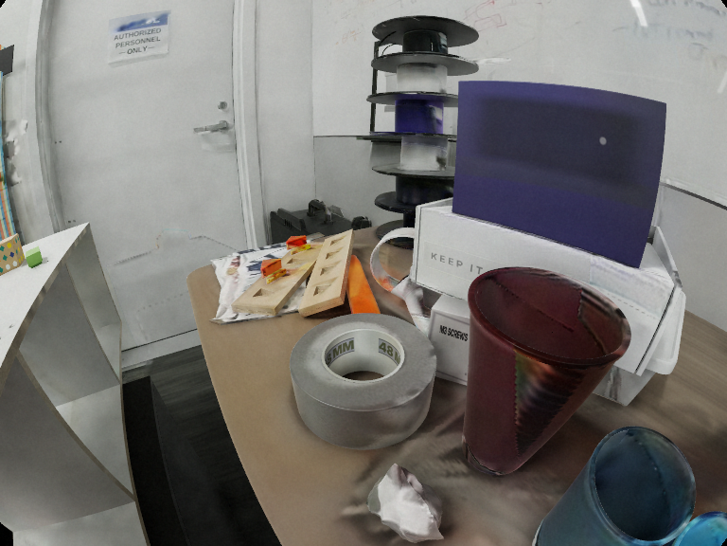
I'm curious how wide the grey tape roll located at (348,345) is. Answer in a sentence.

The span of the grey tape roll located at (348,345) from edge to edge is 99 mm.

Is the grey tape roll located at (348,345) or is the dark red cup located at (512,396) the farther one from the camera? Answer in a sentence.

Comparing the grey tape roll located at (348,345) with the dark red cup located at (512,396), the object at greater depth is the grey tape roll.

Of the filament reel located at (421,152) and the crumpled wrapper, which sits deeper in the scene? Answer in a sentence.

Comparing the crumpled wrapper and the filament reel located at (421,152), the more distant object is the filament reel.

